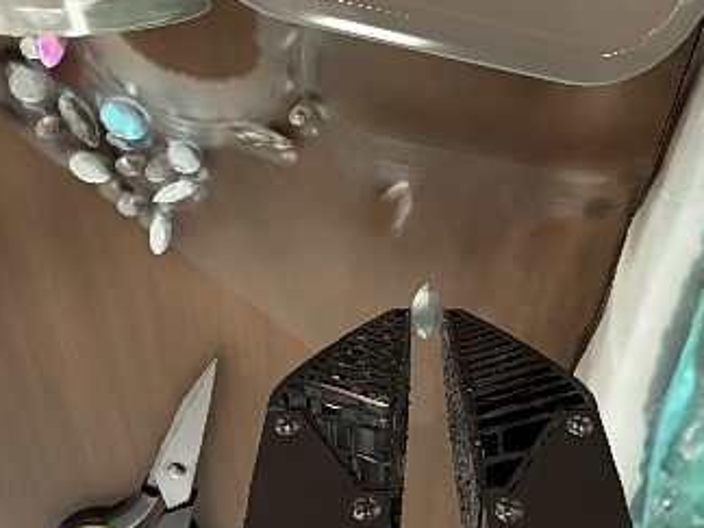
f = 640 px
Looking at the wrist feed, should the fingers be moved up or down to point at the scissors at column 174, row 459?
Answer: Down.
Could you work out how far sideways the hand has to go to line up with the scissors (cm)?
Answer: Left: 10.8 cm.
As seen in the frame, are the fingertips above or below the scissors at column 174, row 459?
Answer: Above.
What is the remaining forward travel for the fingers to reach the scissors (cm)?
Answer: 6.0 cm.
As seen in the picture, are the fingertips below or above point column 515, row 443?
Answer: Above.
